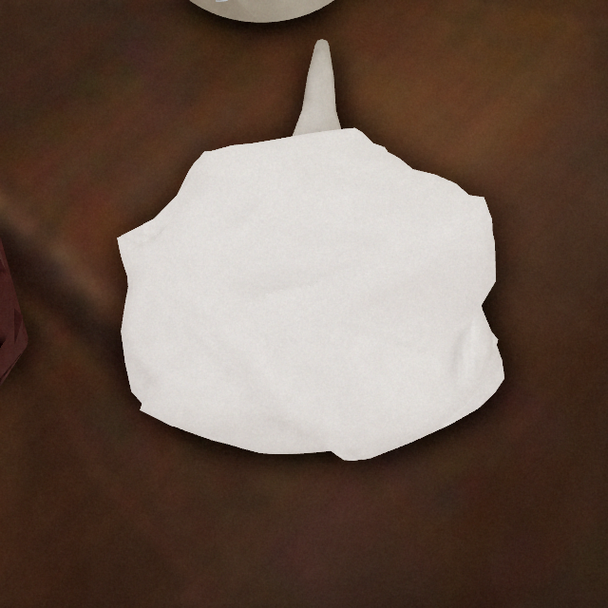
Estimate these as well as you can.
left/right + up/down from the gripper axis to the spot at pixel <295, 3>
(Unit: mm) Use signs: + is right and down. -3, -24
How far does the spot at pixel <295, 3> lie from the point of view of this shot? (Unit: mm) 96
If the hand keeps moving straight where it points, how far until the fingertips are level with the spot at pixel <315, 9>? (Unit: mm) 35
